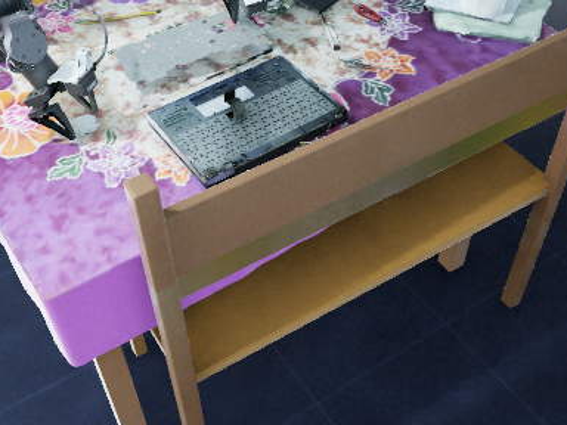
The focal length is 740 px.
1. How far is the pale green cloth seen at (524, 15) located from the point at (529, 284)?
0.78 meters
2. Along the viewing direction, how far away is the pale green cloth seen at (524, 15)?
1.52 meters
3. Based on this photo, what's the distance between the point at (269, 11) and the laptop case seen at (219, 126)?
0.40 meters
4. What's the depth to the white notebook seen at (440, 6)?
1.53 meters
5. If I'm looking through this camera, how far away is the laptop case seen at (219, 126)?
1.29 meters
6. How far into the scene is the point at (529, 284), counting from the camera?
2.00 meters
